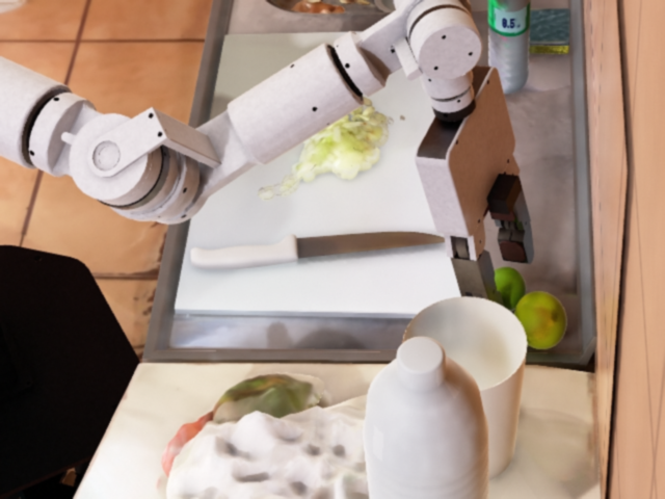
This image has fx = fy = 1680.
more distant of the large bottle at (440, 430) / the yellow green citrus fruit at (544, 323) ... the yellow green citrus fruit
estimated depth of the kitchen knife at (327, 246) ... 2.09 metres
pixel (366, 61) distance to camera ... 1.64 metres
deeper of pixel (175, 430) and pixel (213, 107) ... pixel (213, 107)
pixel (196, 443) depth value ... 1.80 metres
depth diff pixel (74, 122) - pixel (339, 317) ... -0.34 metres
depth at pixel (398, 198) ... 2.15 metres
